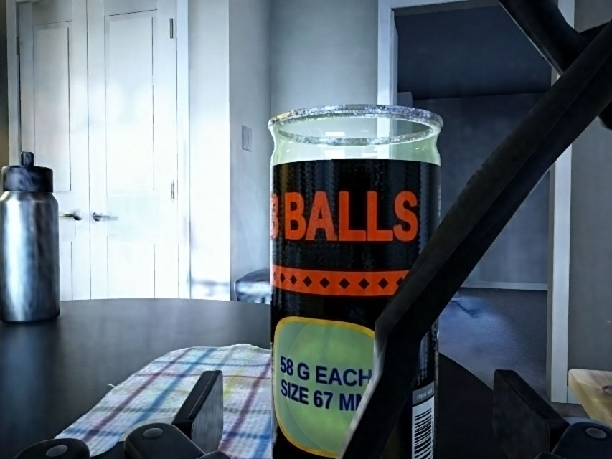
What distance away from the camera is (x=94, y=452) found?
0.339 metres

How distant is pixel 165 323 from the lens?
0.753 metres

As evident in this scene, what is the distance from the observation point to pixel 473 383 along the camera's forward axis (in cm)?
47.8

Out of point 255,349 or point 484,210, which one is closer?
point 484,210

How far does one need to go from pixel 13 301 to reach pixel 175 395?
460mm

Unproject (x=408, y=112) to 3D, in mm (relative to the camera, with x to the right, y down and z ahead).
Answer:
(38, -44, 170)

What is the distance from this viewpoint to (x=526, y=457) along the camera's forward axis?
12.1cm

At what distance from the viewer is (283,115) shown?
0.181 metres

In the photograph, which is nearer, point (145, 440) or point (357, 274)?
point (145, 440)

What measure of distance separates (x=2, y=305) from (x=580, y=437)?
0.857 meters

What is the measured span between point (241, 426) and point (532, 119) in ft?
1.294

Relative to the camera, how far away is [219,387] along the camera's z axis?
0.475 ft

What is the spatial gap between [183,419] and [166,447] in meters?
0.016

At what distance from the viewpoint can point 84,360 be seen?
22.32 inches

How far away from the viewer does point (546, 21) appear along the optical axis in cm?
3.6

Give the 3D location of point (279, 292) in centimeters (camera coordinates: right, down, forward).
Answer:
(-1.1, 2.6, 18.8)

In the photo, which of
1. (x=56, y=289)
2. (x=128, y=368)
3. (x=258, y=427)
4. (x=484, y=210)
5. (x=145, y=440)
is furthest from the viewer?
(x=56, y=289)
